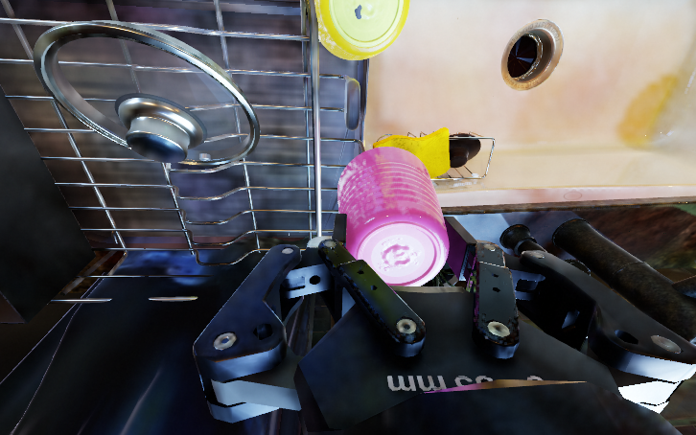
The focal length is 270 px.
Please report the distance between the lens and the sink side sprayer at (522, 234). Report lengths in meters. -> 0.411
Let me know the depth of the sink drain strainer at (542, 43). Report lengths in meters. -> 0.528
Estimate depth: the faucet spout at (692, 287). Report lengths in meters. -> 0.281
